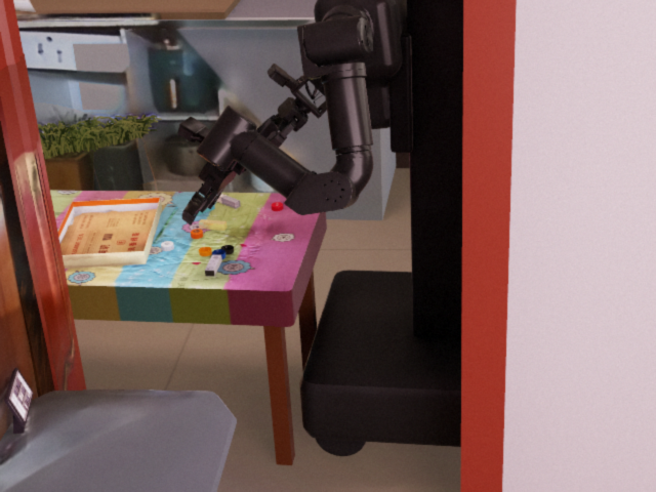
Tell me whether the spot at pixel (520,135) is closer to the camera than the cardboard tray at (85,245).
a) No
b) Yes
b)
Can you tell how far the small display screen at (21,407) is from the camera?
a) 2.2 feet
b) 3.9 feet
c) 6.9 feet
c)
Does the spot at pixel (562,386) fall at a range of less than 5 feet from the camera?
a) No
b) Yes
a)
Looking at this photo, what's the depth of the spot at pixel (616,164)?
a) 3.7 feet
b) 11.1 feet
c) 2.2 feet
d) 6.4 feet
d)
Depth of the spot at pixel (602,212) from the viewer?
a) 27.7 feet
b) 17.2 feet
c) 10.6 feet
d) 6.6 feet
d)
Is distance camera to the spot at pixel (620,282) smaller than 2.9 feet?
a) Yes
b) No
b)
